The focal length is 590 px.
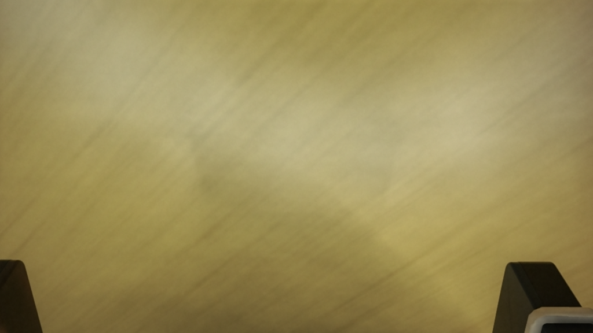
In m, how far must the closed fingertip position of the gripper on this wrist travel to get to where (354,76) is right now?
0.039

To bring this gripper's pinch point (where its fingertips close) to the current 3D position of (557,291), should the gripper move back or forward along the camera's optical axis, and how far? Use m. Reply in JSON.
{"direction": "back", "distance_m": 0.021}

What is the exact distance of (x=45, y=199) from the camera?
13.3 cm

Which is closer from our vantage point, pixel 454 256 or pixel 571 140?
pixel 571 140

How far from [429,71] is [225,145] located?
0.043 metres

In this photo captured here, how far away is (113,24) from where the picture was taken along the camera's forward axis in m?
0.106

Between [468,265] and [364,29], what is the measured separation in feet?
0.210

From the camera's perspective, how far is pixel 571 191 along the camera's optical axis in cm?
12.1

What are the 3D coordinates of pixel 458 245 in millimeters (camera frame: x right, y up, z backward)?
(36, -18, -133)

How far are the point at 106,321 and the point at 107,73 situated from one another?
0.252 feet

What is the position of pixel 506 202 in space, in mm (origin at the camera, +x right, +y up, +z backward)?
(44, -8, -124)

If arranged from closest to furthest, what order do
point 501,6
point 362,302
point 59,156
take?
point 501,6, point 59,156, point 362,302

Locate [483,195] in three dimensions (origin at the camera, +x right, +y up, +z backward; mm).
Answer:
(39, -6, -124)

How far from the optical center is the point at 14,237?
5.56 inches

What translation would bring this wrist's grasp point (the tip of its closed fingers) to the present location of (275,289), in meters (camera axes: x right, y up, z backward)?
(0.000, -0.012, -0.042)

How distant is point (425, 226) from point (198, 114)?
5.5cm

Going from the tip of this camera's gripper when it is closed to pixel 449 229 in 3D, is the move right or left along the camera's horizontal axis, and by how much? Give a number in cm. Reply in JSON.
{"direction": "right", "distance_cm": 3.9}

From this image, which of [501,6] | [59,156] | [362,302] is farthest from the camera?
[362,302]

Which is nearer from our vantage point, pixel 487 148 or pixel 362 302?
pixel 487 148

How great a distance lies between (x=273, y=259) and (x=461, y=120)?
5.5 cm

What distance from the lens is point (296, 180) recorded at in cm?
12.5

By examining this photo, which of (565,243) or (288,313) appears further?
(288,313)

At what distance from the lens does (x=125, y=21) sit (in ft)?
0.346

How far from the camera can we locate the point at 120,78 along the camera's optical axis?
11.3cm

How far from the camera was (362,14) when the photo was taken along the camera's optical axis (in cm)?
10.2

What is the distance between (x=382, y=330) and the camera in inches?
6.01
